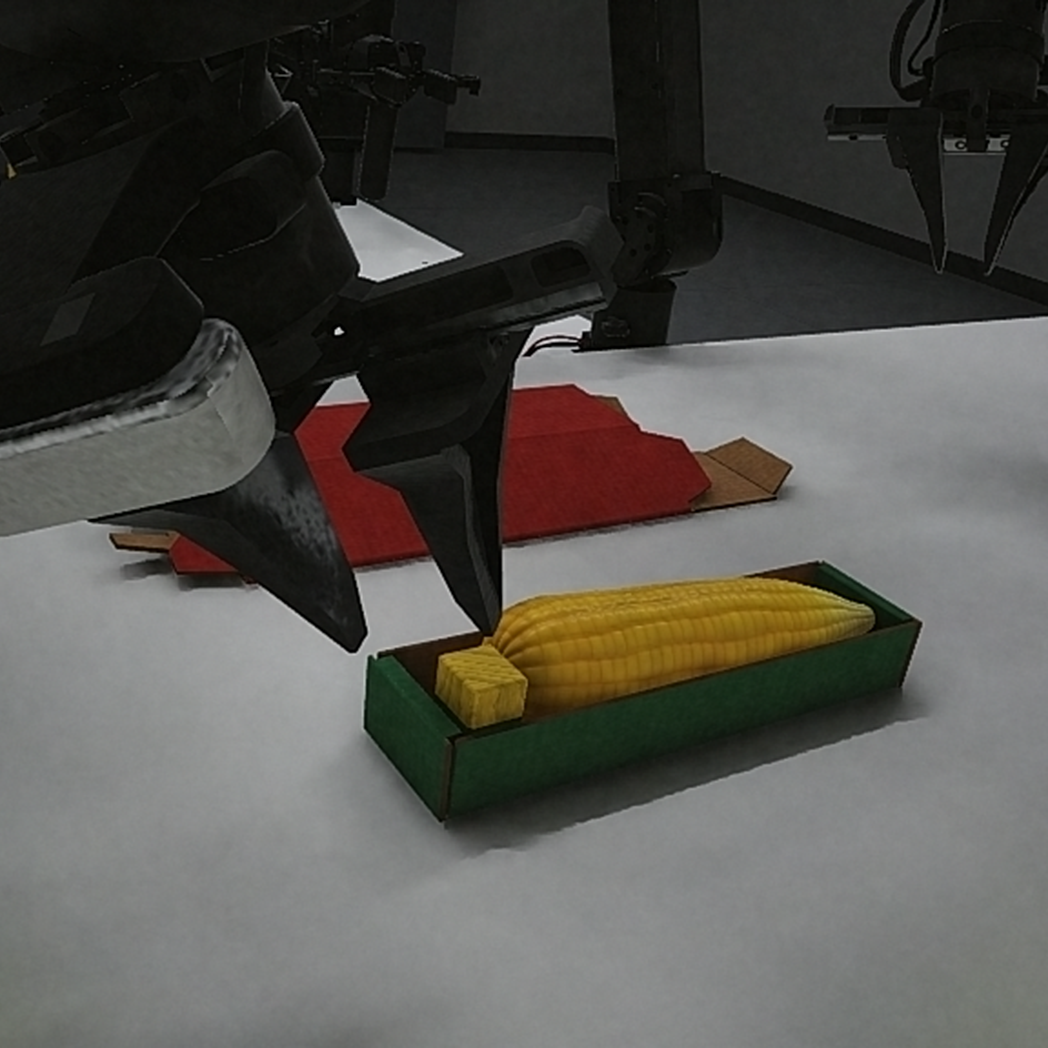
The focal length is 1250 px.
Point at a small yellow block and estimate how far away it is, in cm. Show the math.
Location: (492, 703)
Opposite edges: (469, 649), (490, 729)
Span in the image = sqrt((490 - 469)^2 + (729 - 649)^2) = 83 px
Actual span ≈ 2.8 cm
Distance = focal length * actual span / span in the image = 1250 * 2.8 / 83 = 42.2 cm
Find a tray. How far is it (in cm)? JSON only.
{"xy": [579, 746], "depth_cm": 44.0}
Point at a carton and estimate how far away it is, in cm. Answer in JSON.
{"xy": [575, 479], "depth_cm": 65.8}
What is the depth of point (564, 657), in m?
0.435
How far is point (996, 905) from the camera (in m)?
0.417
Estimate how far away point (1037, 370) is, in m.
1.034
